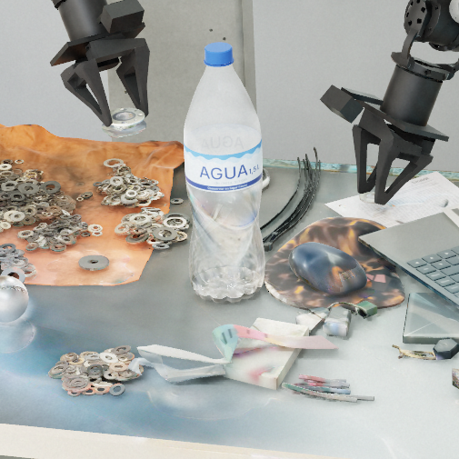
Is the breadth of the clear plastic water bottle smaller than 0.6 feet?
Options: No | Yes
Yes
How far apart, point to point, are the clear plastic water bottle at (217, 116) and the shiny ball at (9, 297)? Roughly is fine.
1 foot.
